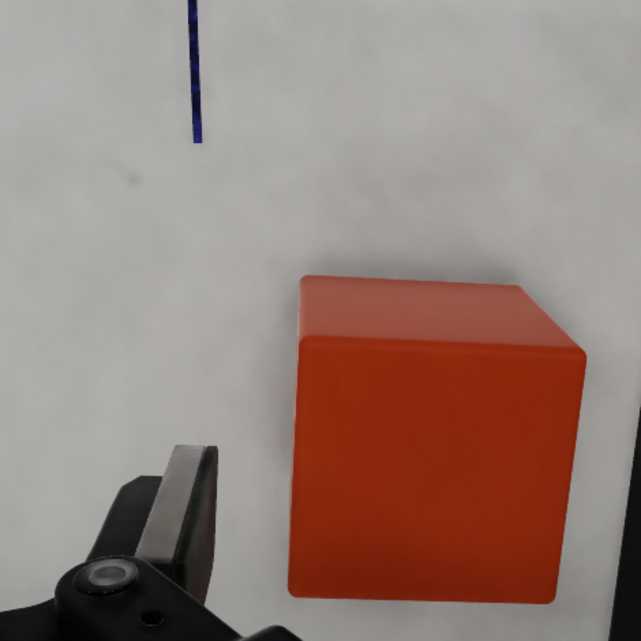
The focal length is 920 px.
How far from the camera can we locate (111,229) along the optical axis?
0.199m

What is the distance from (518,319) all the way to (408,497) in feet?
0.130

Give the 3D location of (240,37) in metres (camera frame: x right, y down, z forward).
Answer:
(-0.016, -0.058, 0.189)

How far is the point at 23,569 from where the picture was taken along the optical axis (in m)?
0.221

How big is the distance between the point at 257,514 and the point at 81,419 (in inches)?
1.82

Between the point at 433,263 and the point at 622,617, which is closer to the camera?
the point at 433,263

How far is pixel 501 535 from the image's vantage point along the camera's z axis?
16.5cm

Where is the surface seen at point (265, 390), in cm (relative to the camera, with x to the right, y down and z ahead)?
(-1.2, 1.6, 21.0)

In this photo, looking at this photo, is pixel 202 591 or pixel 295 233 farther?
pixel 295 233

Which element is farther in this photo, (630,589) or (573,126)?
(630,589)

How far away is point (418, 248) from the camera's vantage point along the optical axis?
0.662ft

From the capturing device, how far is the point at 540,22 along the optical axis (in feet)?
0.620

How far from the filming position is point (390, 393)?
15.7cm

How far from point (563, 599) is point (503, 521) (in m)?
0.075

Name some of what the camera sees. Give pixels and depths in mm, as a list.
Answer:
- red cube (486,437): 160 mm

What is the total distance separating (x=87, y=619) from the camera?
0.319 ft

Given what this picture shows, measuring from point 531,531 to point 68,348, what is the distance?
0.107m

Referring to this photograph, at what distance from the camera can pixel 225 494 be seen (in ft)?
0.712
